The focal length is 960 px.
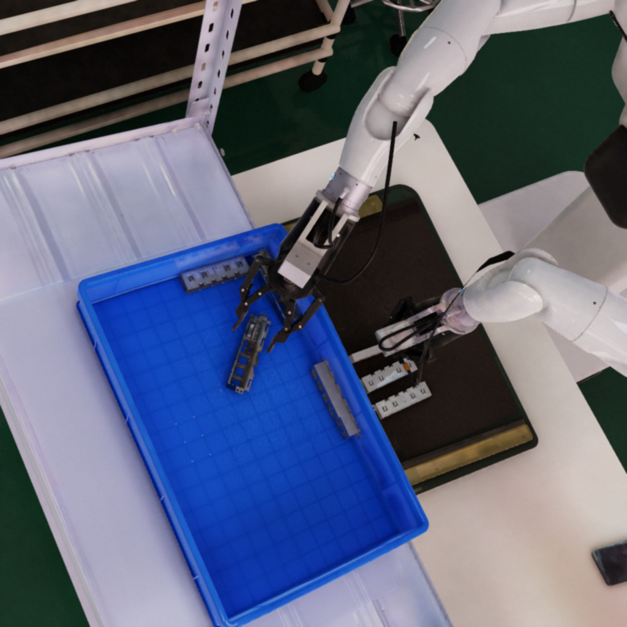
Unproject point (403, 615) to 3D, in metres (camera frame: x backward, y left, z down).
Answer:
(-1.444, -0.136, 0.454)

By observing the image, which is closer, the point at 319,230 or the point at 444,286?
the point at 319,230

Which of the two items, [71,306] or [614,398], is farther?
[614,398]

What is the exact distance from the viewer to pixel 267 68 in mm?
2581

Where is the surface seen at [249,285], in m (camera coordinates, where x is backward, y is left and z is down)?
(-1.458, 0.097, -0.042)

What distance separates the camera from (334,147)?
205.4 centimetres

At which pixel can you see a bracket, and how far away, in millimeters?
(332,395), 1506 millimeters

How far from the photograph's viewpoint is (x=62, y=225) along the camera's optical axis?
4.869ft

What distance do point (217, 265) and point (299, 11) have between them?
4.178 ft

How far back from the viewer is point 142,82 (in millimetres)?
2330

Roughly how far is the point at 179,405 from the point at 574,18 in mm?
842

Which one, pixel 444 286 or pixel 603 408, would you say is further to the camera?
pixel 603 408

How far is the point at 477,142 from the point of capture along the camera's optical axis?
2.949 m

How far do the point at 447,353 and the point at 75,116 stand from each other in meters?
1.133

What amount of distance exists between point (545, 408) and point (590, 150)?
1.357 meters

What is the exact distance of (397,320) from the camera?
67.16 inches

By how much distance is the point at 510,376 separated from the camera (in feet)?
6.458

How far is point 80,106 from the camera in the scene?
2.273 meters
